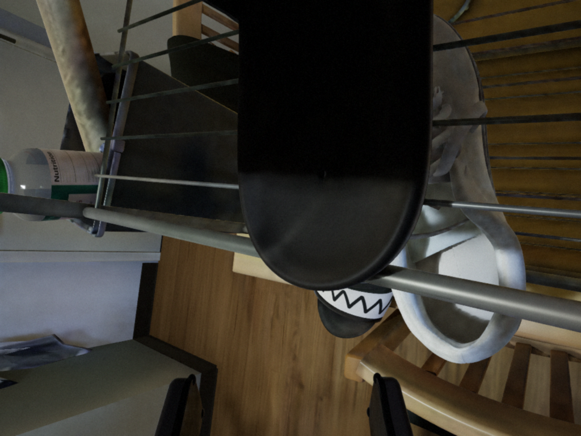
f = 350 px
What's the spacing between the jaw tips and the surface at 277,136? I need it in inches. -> 4.1 inches
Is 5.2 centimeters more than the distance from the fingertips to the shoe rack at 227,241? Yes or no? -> no
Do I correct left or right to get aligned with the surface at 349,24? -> right
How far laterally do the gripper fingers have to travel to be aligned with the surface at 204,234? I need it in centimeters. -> left 5.0 centimeters
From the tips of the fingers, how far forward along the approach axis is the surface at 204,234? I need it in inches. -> 4.3 inches
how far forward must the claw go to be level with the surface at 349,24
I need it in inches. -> 4.0 inches
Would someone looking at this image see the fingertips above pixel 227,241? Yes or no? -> no
